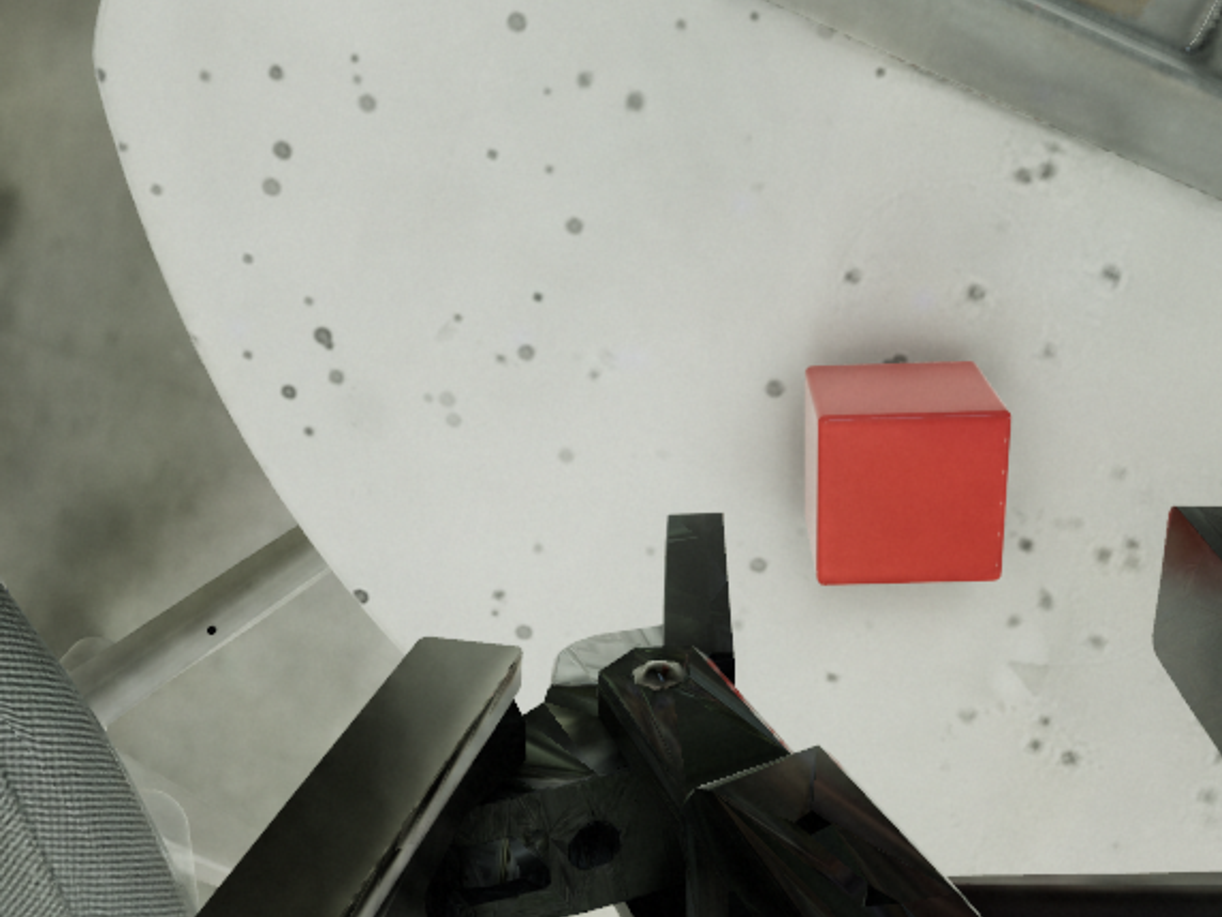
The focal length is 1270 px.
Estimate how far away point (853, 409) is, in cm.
20.0
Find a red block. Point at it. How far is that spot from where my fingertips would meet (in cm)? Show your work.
Where the fingertips would meet: pixel (934, 562), depth ≈ 17.0 cm
Red block: pixel (891, 501), depth ≈ 20.2 cm
Forward = object depth - fingertip depth = 20.2 - 17.0 = 3.2 cm
Right of the fingertips ≈ 0.0 cm
Down from the fingertips ≈ -0.8 cm
Distance = √(forward² + right² + down²) = √(3.2² + 0.0² + (-0.8)²) = 3.3 cm
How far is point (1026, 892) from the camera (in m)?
0.10
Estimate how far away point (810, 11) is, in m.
0.20
